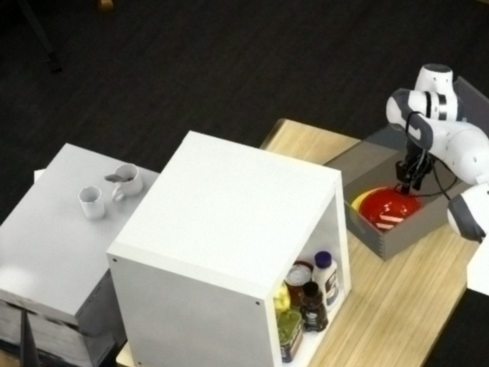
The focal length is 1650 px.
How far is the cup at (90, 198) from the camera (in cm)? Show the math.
Real size: about 9.0 cm
Edge pixels: (88, 186), (94, 220)
Size in pixels = sqrt((94 - 88)^2 + (220 - 186)^2) = 35 px
Depth = focal length * real size / size in pixels = 1650 * 9.0 / 35 = 424.3 cm
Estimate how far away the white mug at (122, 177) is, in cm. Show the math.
Real size: about 8.6 cm
Edge pixels: (119, 166), (129, 197)
Size in pixels = sqrt((129 - 119)^2 + (197 - 166)^2) = 33 px
Depth = focal length * real size / size in pixels = 1650 * 8.6 / 33 = 430.0 cm
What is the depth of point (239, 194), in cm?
375.3
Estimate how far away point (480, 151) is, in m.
3.66
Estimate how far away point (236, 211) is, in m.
3.72
